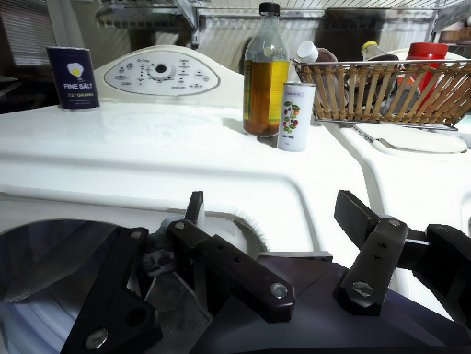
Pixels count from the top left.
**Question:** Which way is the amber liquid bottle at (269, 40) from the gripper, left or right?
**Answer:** right

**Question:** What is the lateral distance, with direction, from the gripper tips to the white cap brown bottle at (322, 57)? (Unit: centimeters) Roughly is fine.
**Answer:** right: 13 centimeters

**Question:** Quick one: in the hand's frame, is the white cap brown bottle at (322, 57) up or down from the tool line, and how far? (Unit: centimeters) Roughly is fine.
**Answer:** up: 11 centimeters

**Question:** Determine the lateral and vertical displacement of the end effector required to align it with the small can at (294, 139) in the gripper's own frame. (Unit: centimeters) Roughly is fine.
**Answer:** right: 6 centimeters, up: 0 centimeters

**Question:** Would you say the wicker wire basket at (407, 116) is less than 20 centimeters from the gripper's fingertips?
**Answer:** no

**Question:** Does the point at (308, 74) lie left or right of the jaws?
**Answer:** right

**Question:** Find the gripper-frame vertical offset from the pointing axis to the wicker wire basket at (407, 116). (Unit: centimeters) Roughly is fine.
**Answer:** up: 2 centimeters

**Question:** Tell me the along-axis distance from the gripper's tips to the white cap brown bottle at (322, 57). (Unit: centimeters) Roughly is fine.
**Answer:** 30 centimeters

